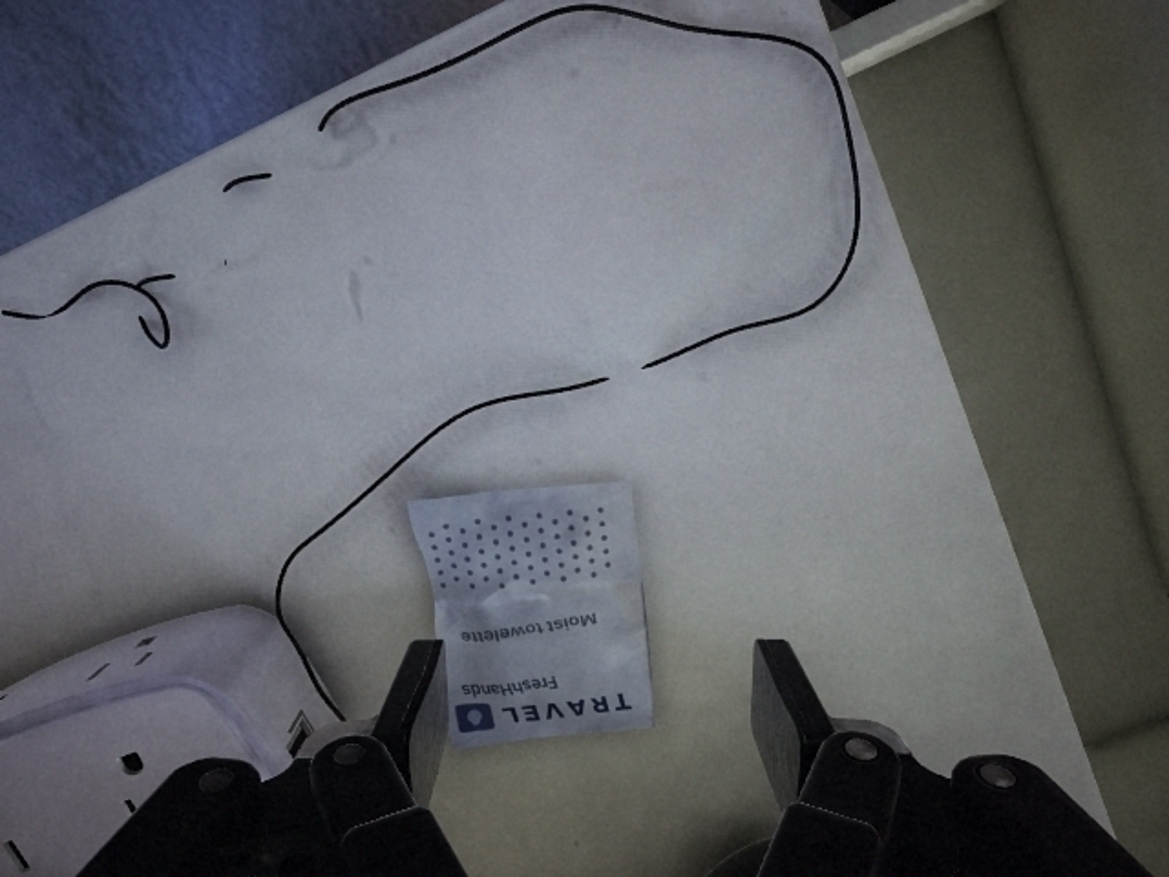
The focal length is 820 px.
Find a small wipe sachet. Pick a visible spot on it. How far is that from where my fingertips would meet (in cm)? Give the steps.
Where the fingertips would meet: pixel (597, 665), depth ≈ 17.9 cm
Small wipe sachet: pixel (539, 583), depth ≈ 22.4 cm
Forward = object depth - fingertip depth = 22.4 - 17.9 = 4.5 cm
Right of the fingertips ≈ -1.5 cm
Down from the fingertips ≈ -1.0 cm
Distance = √(forward² + right² + down²) = √(4.5² + (-1.5)² + (-1.0)²) = 4.8 cm
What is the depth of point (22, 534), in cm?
22.4
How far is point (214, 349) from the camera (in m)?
0.21
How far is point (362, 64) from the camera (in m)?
0.83
